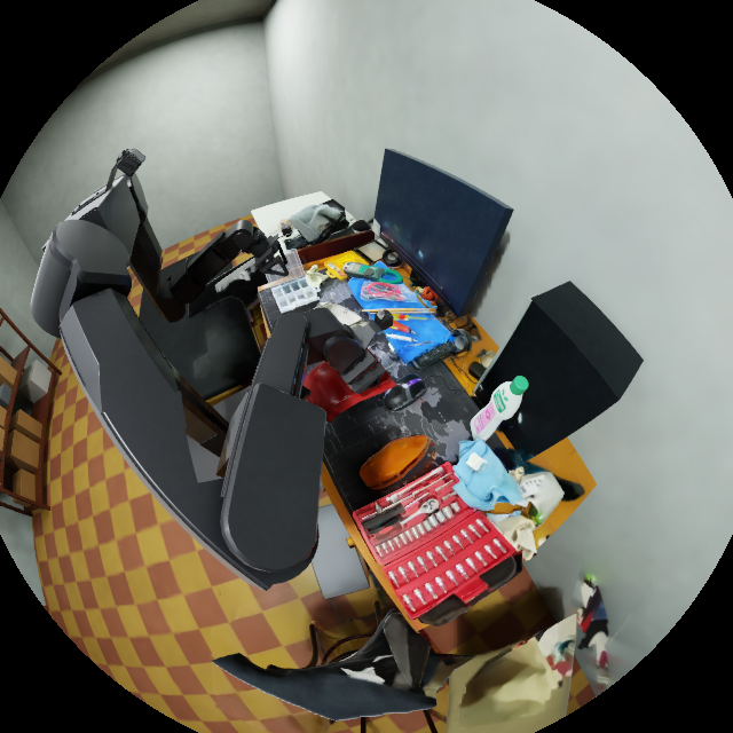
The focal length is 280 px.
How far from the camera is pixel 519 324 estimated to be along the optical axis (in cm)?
46.5

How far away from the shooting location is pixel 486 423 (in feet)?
1.83

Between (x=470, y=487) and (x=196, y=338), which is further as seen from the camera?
(x=196, y=338)

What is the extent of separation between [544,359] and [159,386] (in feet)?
1.84

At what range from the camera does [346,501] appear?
1.794ft

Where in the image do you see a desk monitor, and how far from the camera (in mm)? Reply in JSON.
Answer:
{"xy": [414, 219], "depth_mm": 739}

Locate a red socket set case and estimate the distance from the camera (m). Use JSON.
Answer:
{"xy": [408, 588], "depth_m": 0.397}

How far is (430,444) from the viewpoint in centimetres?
61.9

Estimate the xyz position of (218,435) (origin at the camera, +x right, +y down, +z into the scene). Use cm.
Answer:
(-50.2, 23.4, 82.8)

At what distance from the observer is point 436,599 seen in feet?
1.21

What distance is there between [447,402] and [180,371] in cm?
158.5

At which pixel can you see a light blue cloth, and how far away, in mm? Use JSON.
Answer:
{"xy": [489, 480], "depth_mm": 533}

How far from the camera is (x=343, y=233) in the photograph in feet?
3.55

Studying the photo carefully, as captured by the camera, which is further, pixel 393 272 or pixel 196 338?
pixel 196 338

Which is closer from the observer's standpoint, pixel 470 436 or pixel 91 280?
pixel 91 280

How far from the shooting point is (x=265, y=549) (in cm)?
16.5

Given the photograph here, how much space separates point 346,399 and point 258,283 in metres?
1.58

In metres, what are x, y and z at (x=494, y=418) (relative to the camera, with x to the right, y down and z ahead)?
(0.263, 0.107, 0.523)

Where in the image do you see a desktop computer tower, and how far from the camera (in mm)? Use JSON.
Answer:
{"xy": [589, 378], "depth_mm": 353}

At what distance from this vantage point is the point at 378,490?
560mm

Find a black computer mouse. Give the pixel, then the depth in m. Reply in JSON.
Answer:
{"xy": [412, 384], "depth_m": 0.668}

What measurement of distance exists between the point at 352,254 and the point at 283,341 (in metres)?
0.78
